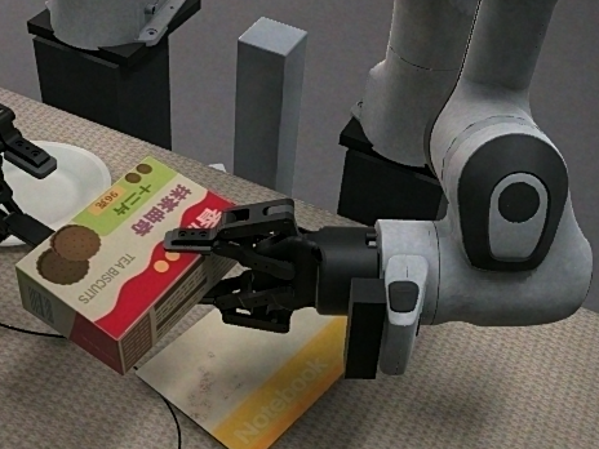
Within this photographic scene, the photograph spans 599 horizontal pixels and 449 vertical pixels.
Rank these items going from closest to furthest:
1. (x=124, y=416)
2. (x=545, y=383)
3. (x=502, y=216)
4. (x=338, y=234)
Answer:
(x=502, y=216)
(x=338, y=234)
(x=124, y=416)
(x=545, y=383)

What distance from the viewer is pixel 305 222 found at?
1.021 meters

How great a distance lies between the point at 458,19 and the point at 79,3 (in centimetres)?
54.3

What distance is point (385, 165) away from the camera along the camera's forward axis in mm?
1114

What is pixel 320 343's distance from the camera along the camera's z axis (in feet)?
2.884

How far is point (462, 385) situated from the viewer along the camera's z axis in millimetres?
865

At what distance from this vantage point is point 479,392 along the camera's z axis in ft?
2.819

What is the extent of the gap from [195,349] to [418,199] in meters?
0.403

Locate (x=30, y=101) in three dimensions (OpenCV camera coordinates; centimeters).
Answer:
(-35.6, -16.4, 114.7)

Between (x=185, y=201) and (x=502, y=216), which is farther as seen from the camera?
(x=185, y=201)

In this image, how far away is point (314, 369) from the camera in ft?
2.806

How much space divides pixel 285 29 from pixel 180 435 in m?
0.692

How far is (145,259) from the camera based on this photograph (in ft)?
2.206

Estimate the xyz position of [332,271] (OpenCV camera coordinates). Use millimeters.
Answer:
(26, 37, 671)

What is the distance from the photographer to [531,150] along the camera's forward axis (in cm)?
62.4

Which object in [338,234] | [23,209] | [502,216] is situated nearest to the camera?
[502,216]

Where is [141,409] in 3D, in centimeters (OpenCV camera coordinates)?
(-14.9, 17.6, 81.9)

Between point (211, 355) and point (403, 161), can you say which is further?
point (403, 161)

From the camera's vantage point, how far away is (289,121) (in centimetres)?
135.1

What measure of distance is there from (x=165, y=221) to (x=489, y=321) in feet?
0.916

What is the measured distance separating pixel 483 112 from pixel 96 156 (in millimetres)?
543

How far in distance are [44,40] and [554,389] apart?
86.6cm

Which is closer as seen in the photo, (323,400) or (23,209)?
(323,400)
